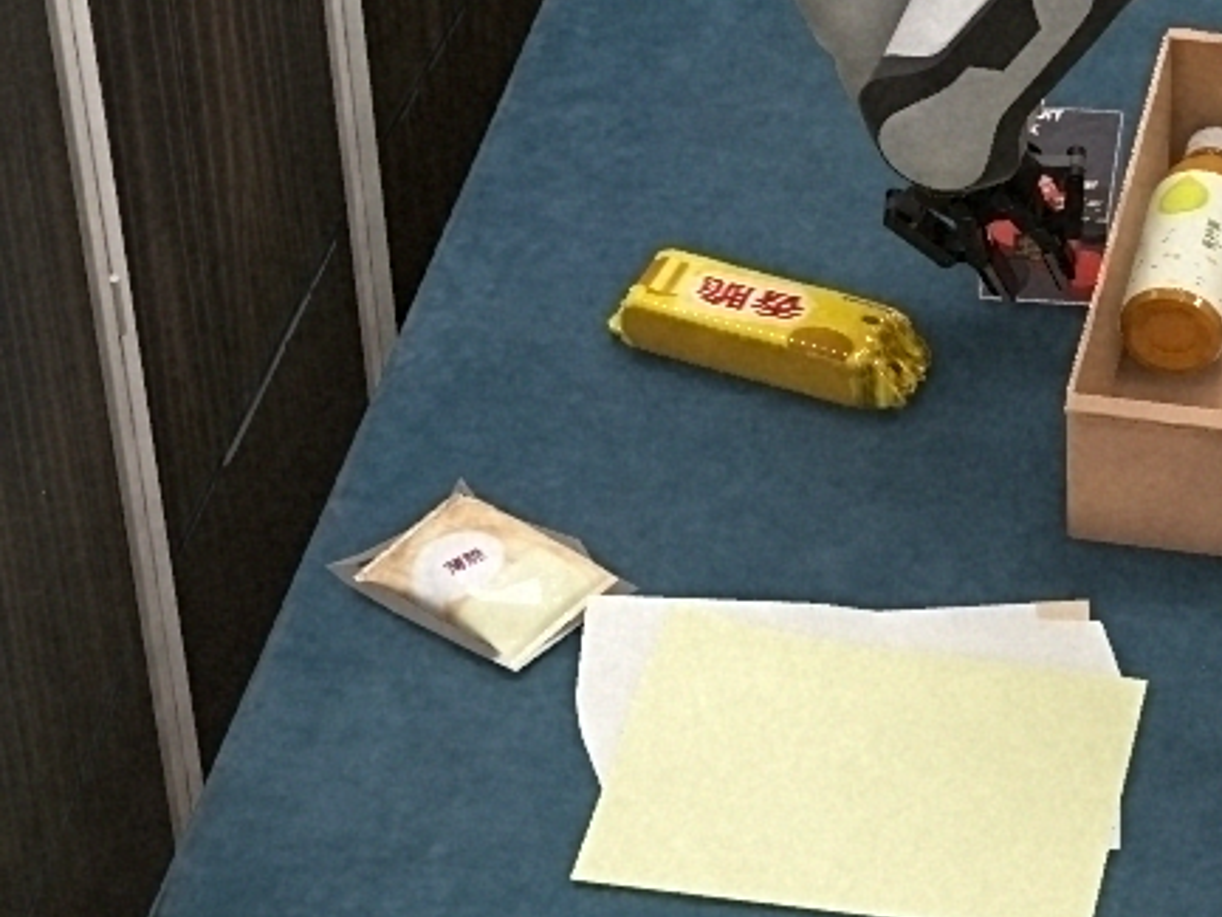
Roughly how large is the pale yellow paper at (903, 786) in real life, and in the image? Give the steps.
Actual size ≈ 29.2 cm
Edges: (621, 740), (1114, 822)
Size in pixels = sqrt((1114 - 621)^2 + (822 - 740)^2) = 500 px
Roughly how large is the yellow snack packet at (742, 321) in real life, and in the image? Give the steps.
Actual size ≈ 19.2 cm
Edges: (629, 290), (925, 371)
Size in pixels = sqrt((925 - 629)^2 + (371 - 290)^2) = 307 px
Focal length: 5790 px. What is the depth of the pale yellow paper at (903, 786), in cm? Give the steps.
Distance from the camera = focal length * actual size / size in pixels = 5790 * 29.2 / 500 = 338.1 cm
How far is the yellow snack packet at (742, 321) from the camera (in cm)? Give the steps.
Distance from the camera = focal length * actual size / size in pixels = 5790 * 19.2 / 307 = 362.1 cm
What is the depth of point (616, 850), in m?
3.292
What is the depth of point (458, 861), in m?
3.294
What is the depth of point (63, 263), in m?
3.487
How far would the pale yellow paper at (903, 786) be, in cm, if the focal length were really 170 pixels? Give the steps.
Distance from the camera = focal length * actual size / size in pixels = 170 * 29.2 / 500 = 9.9 cm
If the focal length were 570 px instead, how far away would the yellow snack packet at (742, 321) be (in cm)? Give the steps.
Distance from the camera = focal length * actual size / size in pixels = 570 * 19.2 / 307 = 35.6 cm
